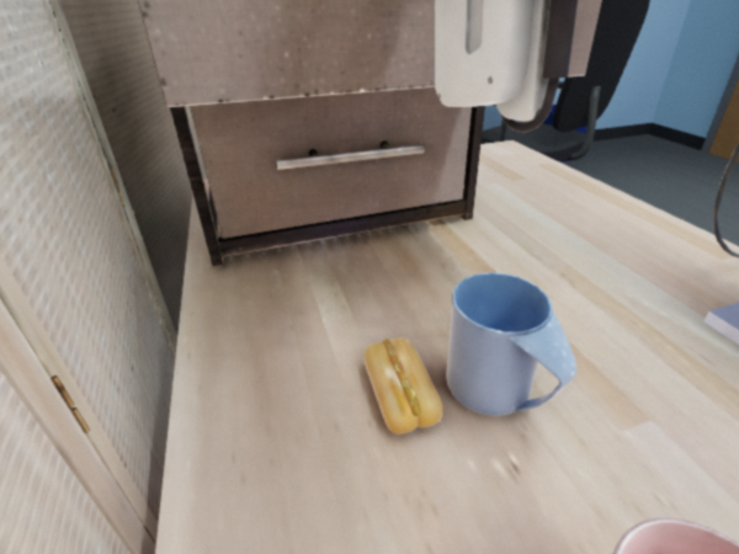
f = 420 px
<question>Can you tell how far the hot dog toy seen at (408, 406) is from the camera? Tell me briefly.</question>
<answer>35 centimeters or so.</answer>
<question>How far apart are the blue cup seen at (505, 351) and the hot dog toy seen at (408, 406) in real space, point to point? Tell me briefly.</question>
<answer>About 9 centimeters apart.</answer>
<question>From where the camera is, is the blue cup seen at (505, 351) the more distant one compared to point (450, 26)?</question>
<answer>Yes</answer>
